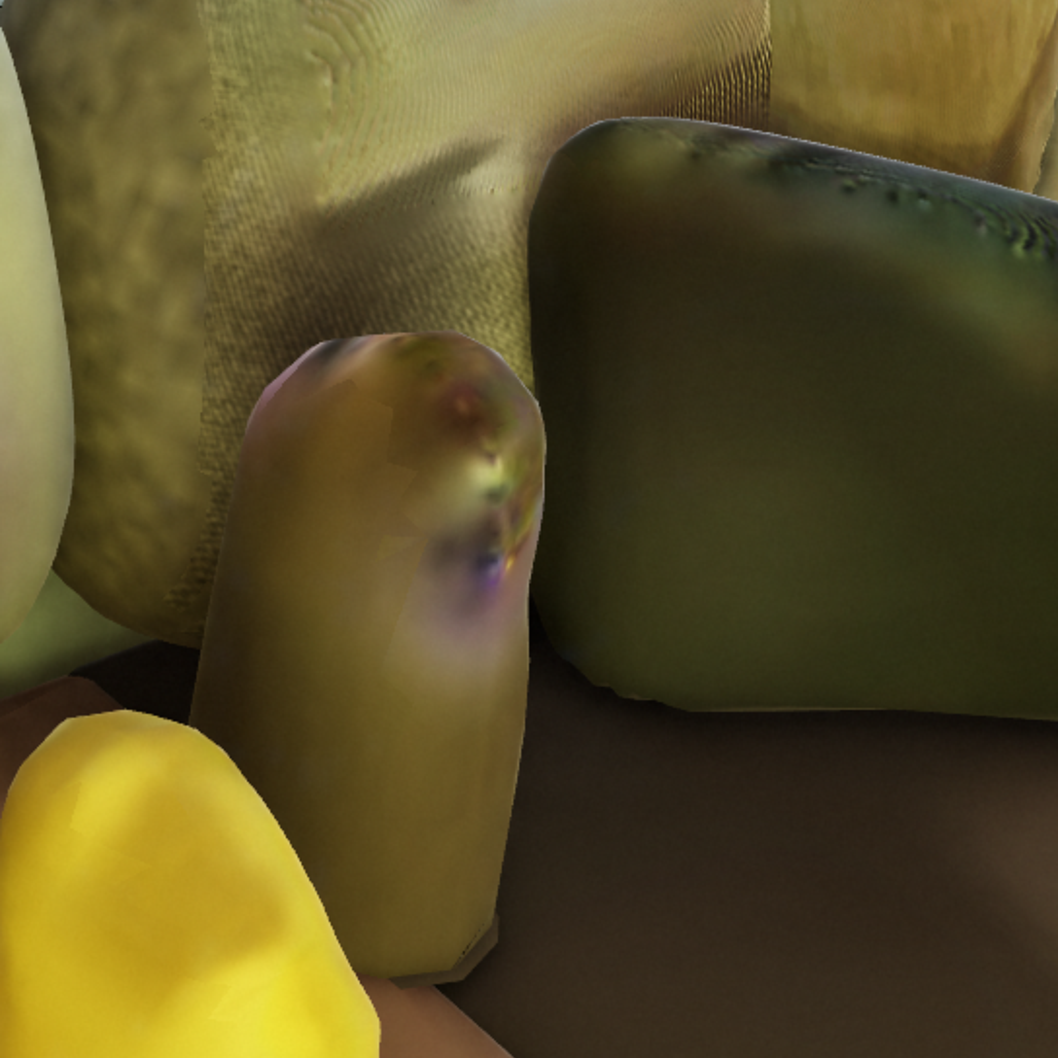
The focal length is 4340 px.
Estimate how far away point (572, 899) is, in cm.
218.5
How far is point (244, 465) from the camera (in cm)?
204.2
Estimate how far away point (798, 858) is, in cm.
223.8
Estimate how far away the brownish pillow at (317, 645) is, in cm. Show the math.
Actual span ≈ 15.9 cm
Edges: (204, 631), (528, 673)
Span in pixels = √((528 - 204)² + (673 - 631)²) = 327 px
Distance = focal length · actual span / span in pixels = 4340 · 15.9 / 327 = 211.0 cm
